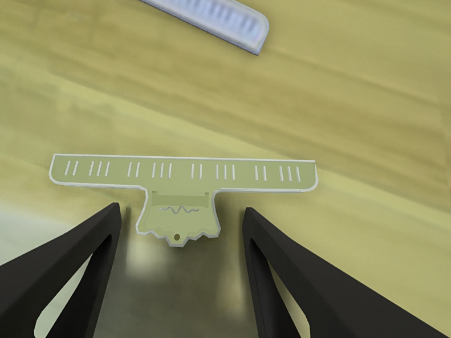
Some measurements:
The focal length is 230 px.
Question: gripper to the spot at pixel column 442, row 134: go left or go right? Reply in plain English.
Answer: Relative to the gripper, the spot at pixel column 442, row 134 is on the right.

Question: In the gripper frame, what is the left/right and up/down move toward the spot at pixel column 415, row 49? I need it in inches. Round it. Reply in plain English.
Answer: To center the spot at pixel column 415, row 49 on the tool axis, the gripper moves 5 inches to the right and 3 inches up.

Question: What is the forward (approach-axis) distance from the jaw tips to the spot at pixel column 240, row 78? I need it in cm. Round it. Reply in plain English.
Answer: The approach-axis offset between the TCP and the spot at pixel column 240, row 78 is 6 centimeters.

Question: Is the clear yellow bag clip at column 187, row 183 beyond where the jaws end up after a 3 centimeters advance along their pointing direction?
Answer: no

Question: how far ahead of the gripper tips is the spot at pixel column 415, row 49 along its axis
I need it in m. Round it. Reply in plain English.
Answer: To be level with the spot at pixel column 415, row 49, the gripper must still advance 0.06 meters.

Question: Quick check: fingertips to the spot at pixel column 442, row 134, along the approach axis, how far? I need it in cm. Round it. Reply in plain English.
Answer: Moving straight along its axis, the tool tip reaches the level of the spot at pixel column 442, row 134 after 3 centimeters.

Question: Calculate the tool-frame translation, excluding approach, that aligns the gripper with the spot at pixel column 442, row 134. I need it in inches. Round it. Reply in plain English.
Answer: To center the spot at pixel column 442, row 134 on the tool axis, the gripper moves 6 inches to the right and 1 inch up.

